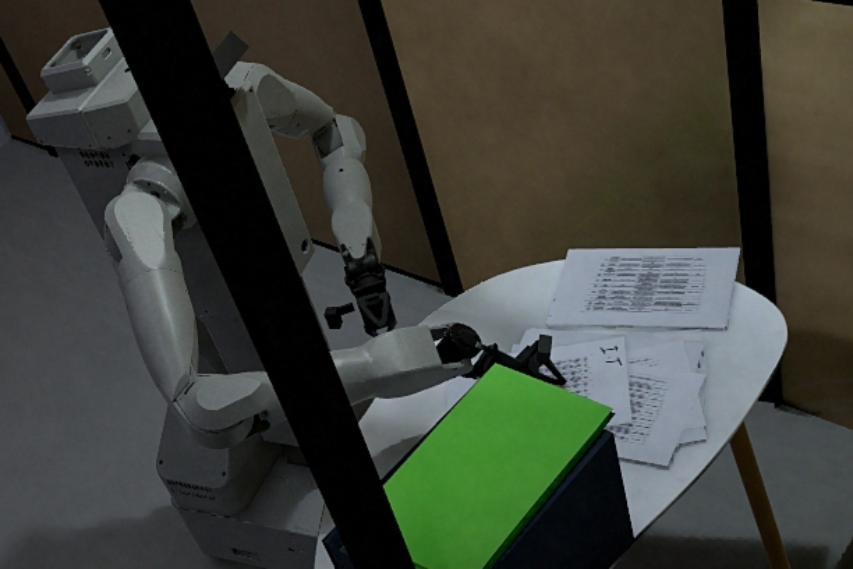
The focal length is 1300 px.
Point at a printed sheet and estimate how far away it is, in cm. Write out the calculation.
Position in the image: (640, 286)
Opposite edges: (557, 287), (731, 287)
Size in the image = 731 − 557 = 174 px
Real size ≈ 32.7 cm
Distance = focal length × real size / size in the image = 1300 × 32.7 / 174 = 244.3 cm
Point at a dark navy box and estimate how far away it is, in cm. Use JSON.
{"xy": [567, 564], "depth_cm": 196.6}
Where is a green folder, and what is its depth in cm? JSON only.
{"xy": [513, 463], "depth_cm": 191.4}
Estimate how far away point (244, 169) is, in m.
1.164
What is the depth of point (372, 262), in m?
2.729
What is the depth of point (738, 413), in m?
2.215
